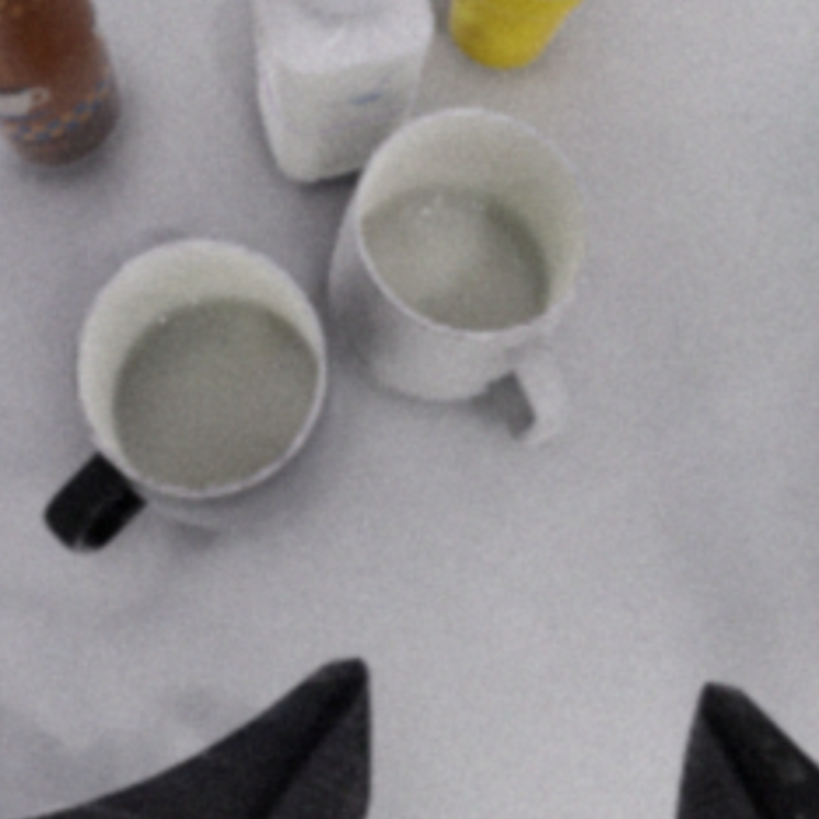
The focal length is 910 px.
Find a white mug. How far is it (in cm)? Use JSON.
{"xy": [421, 239], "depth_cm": 37.4}
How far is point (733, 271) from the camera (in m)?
0.419
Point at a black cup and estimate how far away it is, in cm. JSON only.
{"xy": [194, 330], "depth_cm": 33.8}
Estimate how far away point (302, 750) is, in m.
0.087
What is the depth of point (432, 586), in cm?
36.0
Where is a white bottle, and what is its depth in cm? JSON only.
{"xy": [327, 78], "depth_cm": 29.1}
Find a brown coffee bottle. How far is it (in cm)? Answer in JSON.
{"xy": [50, 89], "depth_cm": 28.7}
